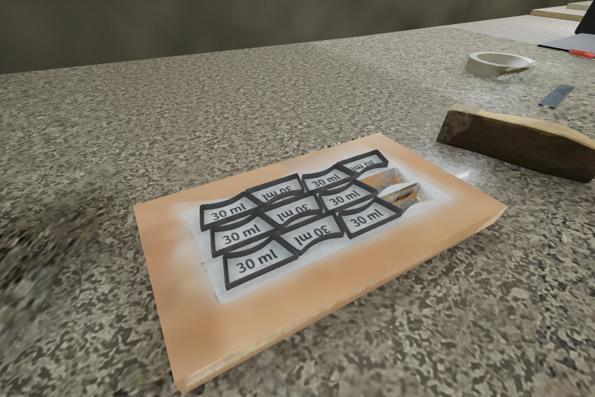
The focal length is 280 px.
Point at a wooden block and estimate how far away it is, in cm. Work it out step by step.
Position in the image: (576, 158)
Opposite edges: (519, 165), (531, 117)
Apparent size = sqrt((531 - 519)^2 + (165 - 117)^2) = 49 px
Actual size ≈ 4.8 cm
Depth = focal length * actual size / apparent size = 280 * 4.8 / 49 = 27.4 cm
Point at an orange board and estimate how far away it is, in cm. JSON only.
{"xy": [270, 229], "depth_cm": 20.7}
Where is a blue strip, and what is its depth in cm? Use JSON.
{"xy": [549, 100], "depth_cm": 42.5}
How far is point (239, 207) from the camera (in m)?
0.224
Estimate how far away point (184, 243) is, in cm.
19.7
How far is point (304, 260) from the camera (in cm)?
18.5
